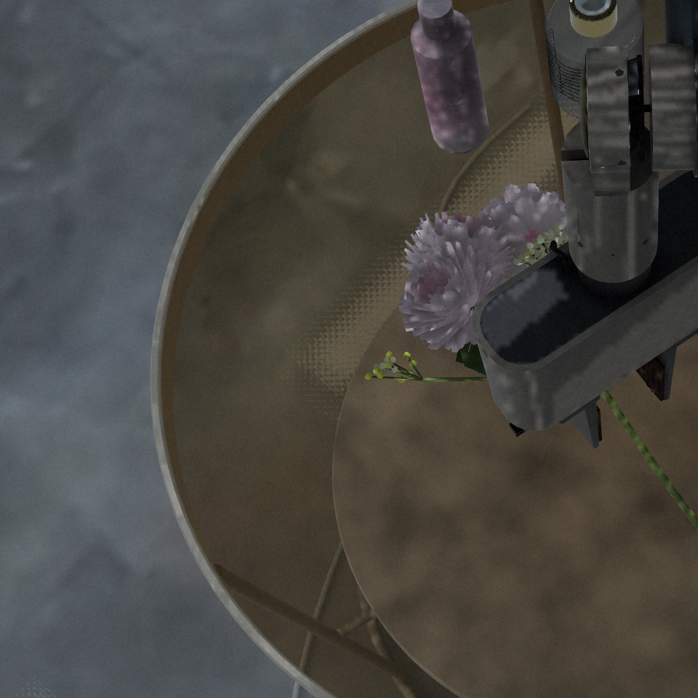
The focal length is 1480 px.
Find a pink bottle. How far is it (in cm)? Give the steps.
Position in the image: (448, 60)
Endpoints: (420, 80), (479, 70)
Size in the image = sqrt((479 - 420)**2 + (80 - 70)**2) = 60 px
Physical size ~ 4.0 cm
Depth = focal length * physical size / size in the image = 1480 * 4.0 / 60 = 98.7 cm
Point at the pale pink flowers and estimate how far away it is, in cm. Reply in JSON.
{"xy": [448, 251], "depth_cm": 90.6}
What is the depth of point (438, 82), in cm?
96.7
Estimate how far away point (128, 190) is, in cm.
163.1
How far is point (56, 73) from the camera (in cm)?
171.0
